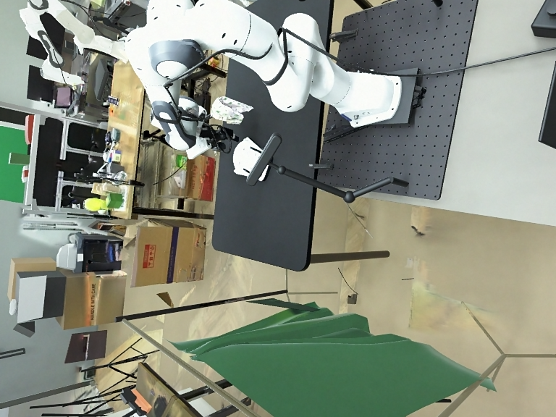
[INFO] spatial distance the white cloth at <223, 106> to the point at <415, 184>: 85 cm
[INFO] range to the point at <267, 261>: 147 cm
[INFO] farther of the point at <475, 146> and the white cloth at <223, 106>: The white cloth at <223, 106>
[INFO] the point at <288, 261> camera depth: 138 cm
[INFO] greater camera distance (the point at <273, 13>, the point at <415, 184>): The point at <273, 13>
